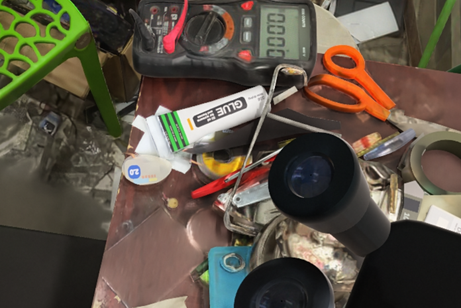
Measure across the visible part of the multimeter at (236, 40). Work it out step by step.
Physical size ≈ 18.4 cm
Endpoints: (132, 44), (316, 38)
Size in the image = √((316 - 132)² + (44 - 38)²) = 184 px
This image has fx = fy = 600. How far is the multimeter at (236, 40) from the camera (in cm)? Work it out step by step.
Distance = focal length × physical size / size in the image = 600 × 18.4 / 184 = 60.0 cm
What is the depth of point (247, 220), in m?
0.561
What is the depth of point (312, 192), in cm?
25.0
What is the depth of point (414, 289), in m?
0.278
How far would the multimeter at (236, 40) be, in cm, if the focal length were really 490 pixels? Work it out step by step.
Distance = focal length × physical size / size in the image = 490 × 18.4 / 184 = 49.0 cm
